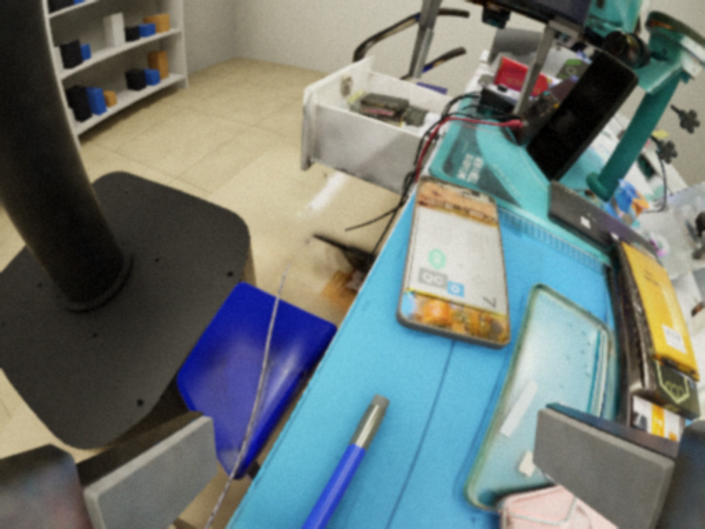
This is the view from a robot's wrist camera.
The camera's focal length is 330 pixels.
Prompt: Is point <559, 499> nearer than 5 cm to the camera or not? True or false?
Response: false

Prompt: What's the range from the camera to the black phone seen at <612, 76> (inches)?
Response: 8.9 in

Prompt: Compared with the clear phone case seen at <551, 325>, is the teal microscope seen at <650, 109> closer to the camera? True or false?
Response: false

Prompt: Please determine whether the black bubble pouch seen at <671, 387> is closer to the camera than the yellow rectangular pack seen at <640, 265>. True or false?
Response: true

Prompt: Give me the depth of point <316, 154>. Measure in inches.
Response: 25.8 in

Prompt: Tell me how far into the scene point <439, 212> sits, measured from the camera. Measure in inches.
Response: 9.3 in

